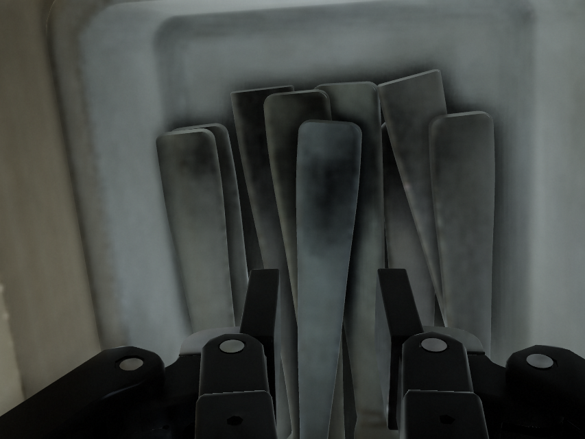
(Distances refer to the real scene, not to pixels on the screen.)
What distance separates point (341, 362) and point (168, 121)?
9.1 cm

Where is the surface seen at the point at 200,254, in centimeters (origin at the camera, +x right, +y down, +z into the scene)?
(-2.7, 1.0, 22.4)

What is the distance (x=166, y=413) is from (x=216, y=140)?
10.1 centimetres

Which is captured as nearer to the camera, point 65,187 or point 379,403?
point 65,187

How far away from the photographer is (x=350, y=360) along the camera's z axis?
0.786ft

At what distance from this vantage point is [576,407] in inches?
4.87

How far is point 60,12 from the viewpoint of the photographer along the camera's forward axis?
169 millimetres

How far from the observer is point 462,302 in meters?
0.224

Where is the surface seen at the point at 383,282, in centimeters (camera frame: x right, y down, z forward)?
(2.1, 1.4, 17.4)

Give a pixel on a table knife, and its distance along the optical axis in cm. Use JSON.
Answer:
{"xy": [453, 183], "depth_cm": 21.2}

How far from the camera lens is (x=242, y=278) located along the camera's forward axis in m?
0.232

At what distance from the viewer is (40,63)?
16.8cm

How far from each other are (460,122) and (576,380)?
95 mm

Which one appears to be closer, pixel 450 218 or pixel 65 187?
pixel 65 187

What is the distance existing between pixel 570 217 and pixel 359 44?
0.074 meters

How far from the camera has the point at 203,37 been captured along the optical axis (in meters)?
0.216

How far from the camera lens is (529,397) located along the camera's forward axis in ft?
0.428
